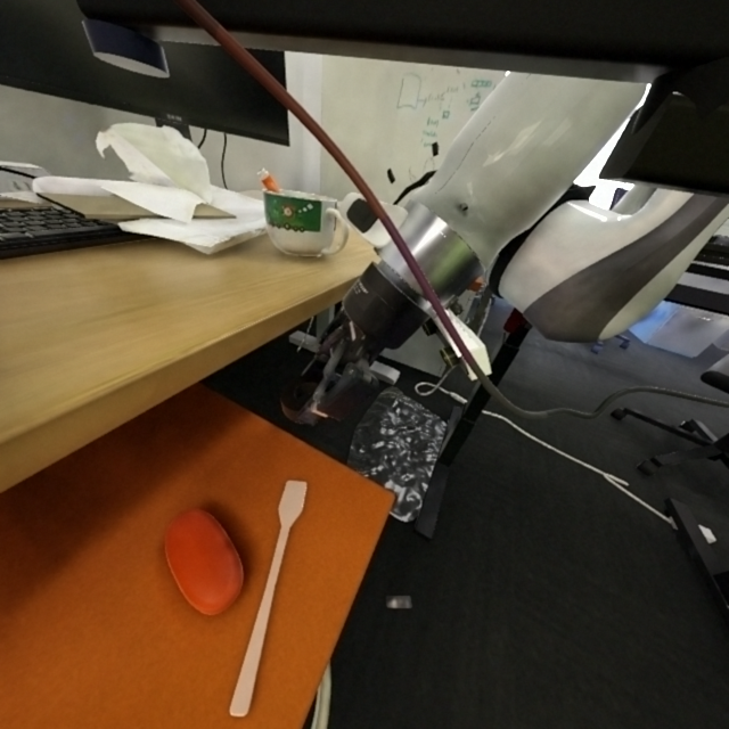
For this image, determine the depth of the white napkin near [166, 161].

0.390m.

For this image, determine the depth of the office chair near [712, 447].

1.028m.

For this image, determine the depth of the spot at [57, 668].

0.157m.

For this image, determine the depth of the spot at [354, 247].

0.547m.

For this image, determine the depth of the spot at [240, 347].

0.226m.

